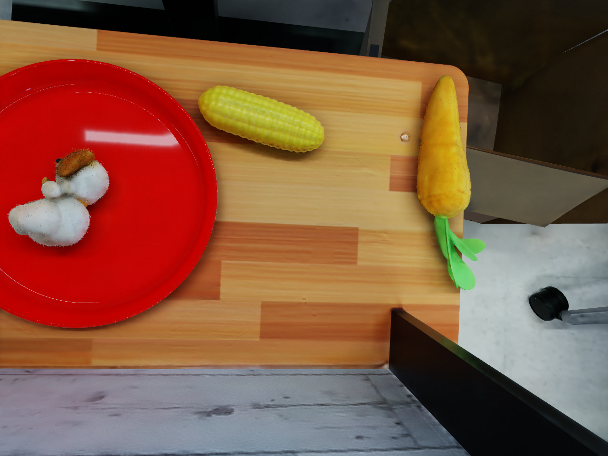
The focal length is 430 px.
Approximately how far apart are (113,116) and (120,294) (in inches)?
5.07

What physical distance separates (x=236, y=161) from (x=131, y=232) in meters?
0.093

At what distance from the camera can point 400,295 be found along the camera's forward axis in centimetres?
34.8

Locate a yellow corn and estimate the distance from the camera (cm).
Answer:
(219,101), 29.6 cm

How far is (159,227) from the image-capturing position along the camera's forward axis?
0.317m

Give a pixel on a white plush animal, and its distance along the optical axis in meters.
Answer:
(62,209), 0.268 meters

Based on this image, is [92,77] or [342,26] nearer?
[92,77]

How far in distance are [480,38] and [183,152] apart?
0.695 m

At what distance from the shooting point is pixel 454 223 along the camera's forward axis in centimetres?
35.5

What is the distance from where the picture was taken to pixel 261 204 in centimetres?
33.2

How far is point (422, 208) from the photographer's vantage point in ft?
1.150

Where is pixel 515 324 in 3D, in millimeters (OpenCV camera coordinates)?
(486, 222, 993)

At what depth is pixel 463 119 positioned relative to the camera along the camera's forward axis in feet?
1.167

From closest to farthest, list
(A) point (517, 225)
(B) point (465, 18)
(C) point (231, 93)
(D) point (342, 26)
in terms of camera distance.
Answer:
(C) point (231, 93) → (B) point (465, 18) → (D) point (342, 26) → (A) point (517, 225)

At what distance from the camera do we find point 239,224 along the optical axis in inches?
12.96

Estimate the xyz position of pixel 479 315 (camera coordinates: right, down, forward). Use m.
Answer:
(0.397, 0.197, 0.978)

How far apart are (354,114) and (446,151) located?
7.7 centimetres

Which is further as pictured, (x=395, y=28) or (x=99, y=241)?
(x=395, y=28)

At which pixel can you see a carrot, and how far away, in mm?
(433, 185), 317 mm

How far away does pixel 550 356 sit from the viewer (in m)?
1.008
